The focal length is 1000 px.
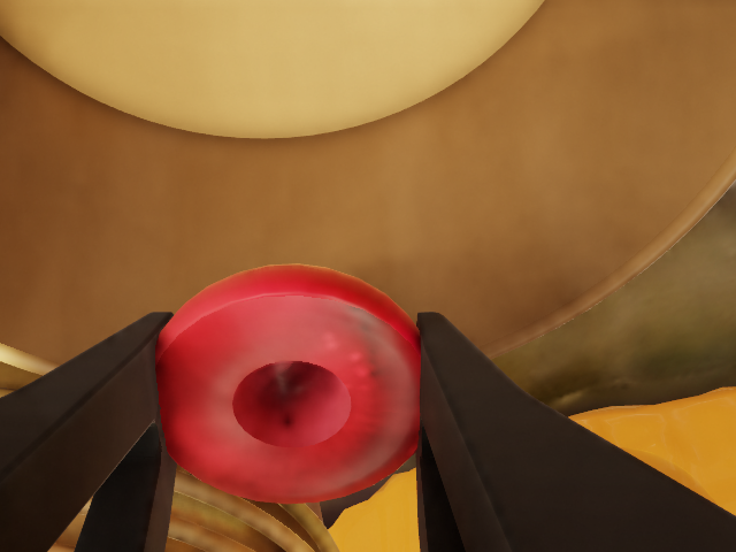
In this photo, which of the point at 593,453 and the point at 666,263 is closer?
the point at 593,453

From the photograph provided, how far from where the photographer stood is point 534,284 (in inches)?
6.30

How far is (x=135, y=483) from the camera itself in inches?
4.40

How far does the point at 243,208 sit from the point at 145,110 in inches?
1.11

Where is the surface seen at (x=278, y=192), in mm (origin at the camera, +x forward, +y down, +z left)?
(191, -16, 17)

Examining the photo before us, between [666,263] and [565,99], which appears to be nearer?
[565,99]

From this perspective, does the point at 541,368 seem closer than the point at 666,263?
No

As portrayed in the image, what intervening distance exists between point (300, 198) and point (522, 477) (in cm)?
12.6

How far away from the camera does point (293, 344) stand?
110 millimetres

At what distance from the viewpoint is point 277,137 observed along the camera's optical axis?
0.658 ft

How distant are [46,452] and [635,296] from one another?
18.8cm

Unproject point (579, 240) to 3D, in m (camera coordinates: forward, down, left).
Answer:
(0.158, -0.006, -0.033)

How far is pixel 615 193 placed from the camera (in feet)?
0.509

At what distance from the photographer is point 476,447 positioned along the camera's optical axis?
0.247ft

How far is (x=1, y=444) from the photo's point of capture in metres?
0.076

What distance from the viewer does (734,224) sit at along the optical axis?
23.0 centimetres

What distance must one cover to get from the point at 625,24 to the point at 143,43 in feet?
0.281

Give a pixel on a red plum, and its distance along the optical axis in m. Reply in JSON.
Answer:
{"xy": [257, 373], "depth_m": 0.121}
